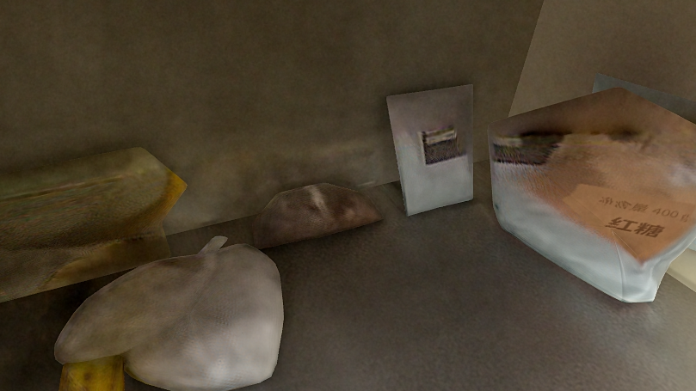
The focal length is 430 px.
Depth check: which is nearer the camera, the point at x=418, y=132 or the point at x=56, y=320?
The point at x=56, y=320.
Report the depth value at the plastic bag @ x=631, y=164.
38.1 centimetres.
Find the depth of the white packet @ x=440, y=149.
51.6 centimetres.
